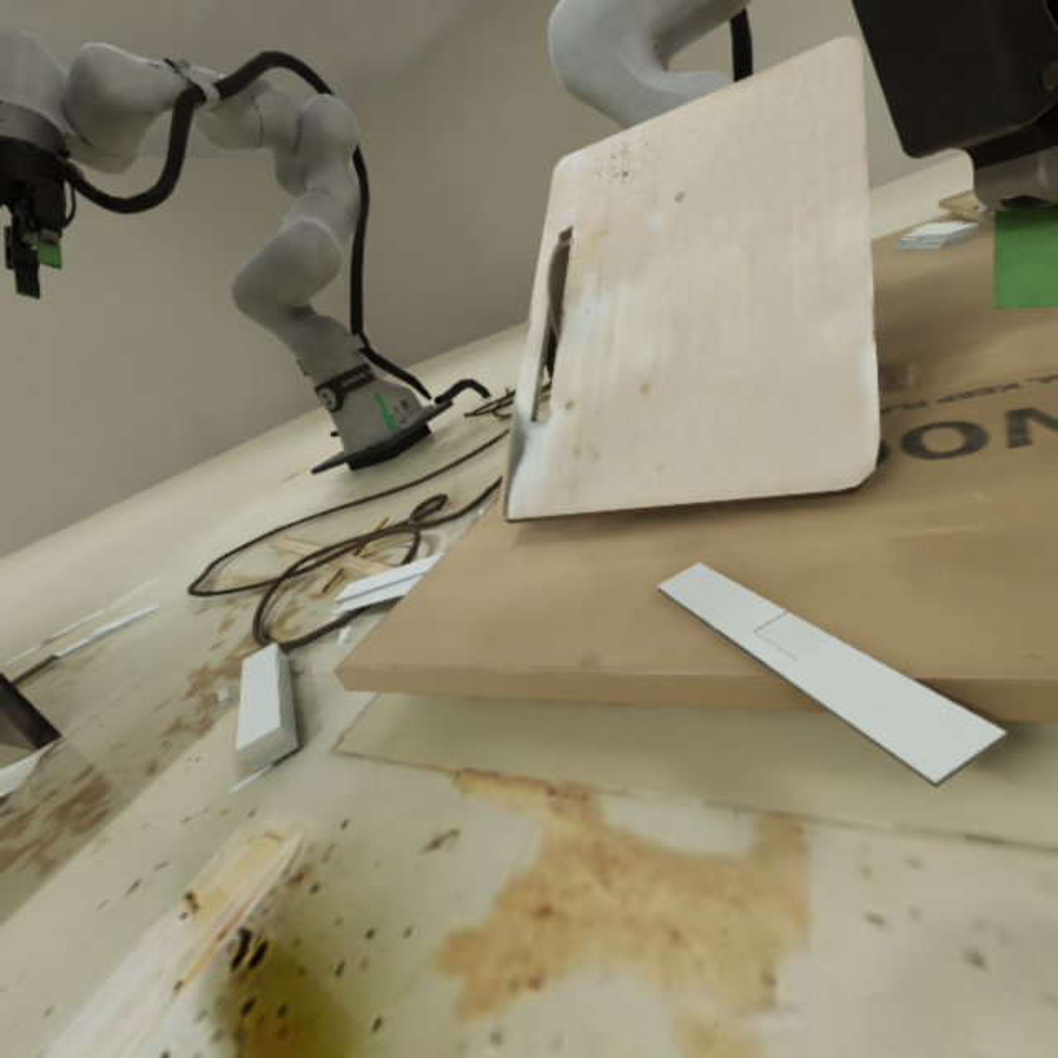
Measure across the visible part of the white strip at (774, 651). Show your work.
Physical size ≈ 12.9 cm
Endpoints: (656, 586), (973, 760)
Size in the image = √((973 - 656)² + (760 - 586)²) = 362 px
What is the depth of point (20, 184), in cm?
68.3
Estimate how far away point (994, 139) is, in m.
0.118
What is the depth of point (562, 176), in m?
0.445
